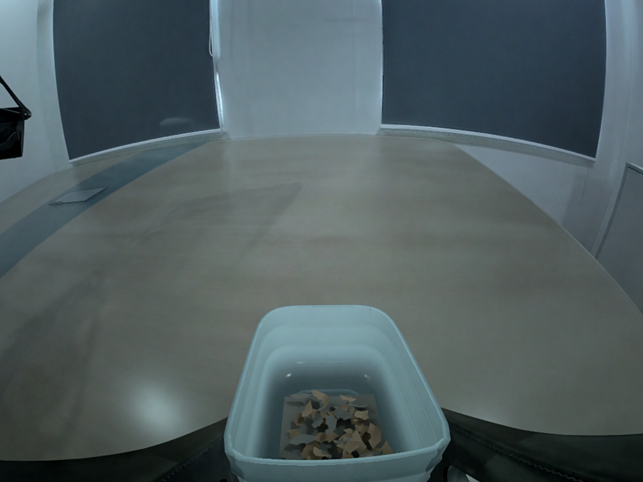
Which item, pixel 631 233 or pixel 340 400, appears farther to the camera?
pixel 631 233

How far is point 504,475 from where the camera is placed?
25 mm

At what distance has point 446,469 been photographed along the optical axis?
43mm

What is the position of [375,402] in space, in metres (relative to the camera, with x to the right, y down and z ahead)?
(0.019, 0.057, 0.084)

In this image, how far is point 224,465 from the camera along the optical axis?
0.137 ft

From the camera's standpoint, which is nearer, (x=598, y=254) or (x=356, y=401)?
(x=356, y=401)

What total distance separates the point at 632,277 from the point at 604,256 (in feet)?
0.64

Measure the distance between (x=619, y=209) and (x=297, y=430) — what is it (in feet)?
4.50

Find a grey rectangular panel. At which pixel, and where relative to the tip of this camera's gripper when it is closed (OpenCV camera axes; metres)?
(78, 195), offset (-0.752, -0.192, 0.553)

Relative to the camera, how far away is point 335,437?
6.7 centimetres

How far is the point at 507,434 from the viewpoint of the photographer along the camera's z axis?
0.106ft

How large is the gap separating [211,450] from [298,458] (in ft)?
0.11

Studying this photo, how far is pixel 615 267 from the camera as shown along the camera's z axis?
26.68 inches

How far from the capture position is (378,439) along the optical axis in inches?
2.49

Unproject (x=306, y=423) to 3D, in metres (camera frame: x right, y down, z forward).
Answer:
(-0.005, 0.059, 0.075)

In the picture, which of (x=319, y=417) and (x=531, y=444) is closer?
(x=531, y=444)

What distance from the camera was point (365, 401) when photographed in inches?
3.35
